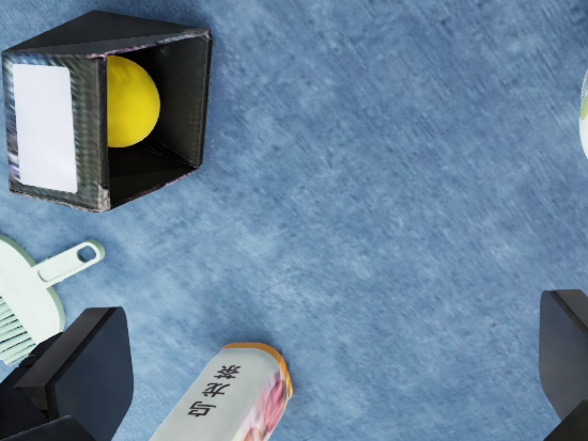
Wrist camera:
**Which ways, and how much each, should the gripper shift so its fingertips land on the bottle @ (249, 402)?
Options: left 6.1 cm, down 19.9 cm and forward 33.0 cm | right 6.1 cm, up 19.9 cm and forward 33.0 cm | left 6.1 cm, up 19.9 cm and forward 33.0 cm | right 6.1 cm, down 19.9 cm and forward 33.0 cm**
left 6.1 cm, down 19.9 cm and forward 33.0 cm

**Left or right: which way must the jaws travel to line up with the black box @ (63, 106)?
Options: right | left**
left

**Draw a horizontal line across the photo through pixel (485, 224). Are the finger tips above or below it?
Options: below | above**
below

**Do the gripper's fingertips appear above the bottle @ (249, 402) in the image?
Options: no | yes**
yes

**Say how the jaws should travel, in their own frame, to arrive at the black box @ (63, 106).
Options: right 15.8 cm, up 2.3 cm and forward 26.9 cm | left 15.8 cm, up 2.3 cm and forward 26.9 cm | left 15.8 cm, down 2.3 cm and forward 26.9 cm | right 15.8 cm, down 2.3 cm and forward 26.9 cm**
left 15.8 cm, up 2.3 cm and forward 26.9 cm

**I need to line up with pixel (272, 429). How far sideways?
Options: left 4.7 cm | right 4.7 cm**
left 4.7 cm

